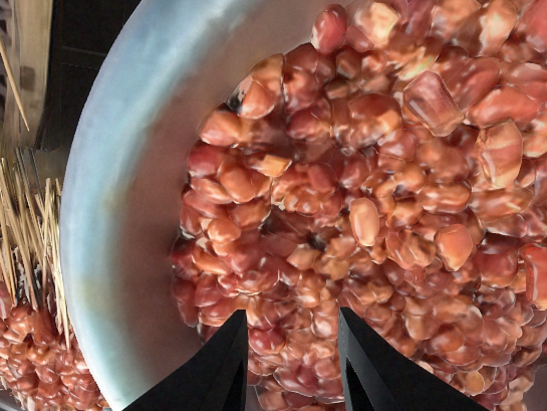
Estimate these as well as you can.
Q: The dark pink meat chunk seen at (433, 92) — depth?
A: 194 millimetres.
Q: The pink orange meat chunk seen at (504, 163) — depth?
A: 202 millimetres.
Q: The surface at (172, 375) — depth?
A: 70 millimetres.
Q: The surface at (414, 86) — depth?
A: 196 millimetres.
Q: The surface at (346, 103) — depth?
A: 236 millimetres.
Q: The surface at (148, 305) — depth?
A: 249 millimetres.
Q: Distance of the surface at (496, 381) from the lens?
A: 305 millimetres.
